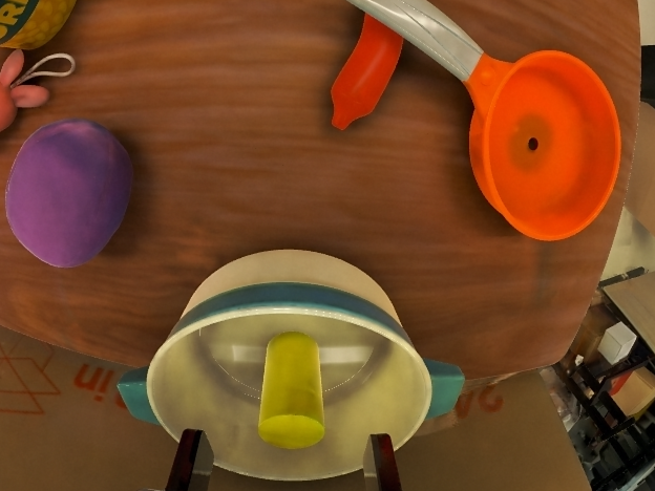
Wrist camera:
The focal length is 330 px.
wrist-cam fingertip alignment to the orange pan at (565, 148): 5.9 inches to the right and 3.8 inches up
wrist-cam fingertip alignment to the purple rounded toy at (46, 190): 3.4 inches to the left and 3.4 inches up
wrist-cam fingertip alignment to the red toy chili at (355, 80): 1.0 inches to the right and 4.7 inches up
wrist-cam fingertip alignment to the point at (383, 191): 1.7 inches to the right and 2.7 inches up
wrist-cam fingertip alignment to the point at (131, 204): 3.2 inches to the left and 2.5 inches up
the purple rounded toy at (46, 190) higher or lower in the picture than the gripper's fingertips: higher
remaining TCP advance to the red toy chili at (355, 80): 2.4 inches
